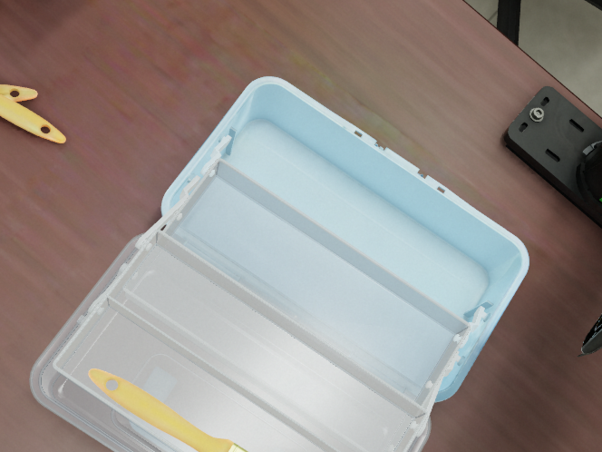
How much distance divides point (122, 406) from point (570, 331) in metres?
0.393

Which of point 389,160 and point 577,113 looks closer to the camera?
point 389,160

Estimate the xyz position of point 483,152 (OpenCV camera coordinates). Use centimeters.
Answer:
(16.0, -6.5, 88.2)

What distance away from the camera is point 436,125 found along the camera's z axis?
881 millimetres

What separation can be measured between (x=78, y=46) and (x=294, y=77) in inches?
7.07

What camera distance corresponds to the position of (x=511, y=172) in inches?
34.68

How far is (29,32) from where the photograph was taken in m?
0.835

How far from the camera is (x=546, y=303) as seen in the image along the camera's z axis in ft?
2.775

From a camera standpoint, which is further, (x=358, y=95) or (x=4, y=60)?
(x=358, y=95)

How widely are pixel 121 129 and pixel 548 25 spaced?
122.5 centimetres

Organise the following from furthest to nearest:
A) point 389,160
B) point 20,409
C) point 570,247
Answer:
point 570,247
point 389,160
point 20,409

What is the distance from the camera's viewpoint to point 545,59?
5.994ft

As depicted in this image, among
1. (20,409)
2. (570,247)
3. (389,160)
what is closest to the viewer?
(20,409)

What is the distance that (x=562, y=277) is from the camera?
857mm

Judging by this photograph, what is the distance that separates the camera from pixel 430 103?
888 millimetres

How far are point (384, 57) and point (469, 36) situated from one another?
0.282 ft

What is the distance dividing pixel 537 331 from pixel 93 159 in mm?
388

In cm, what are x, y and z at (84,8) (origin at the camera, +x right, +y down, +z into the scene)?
(-17.9, -18.0, 85.2)

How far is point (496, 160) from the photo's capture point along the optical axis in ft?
2.894

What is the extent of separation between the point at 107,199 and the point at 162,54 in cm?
13.7

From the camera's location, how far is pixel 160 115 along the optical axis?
833 millimetres

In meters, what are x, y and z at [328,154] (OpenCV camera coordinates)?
(0.023, -0.059, 0.836)
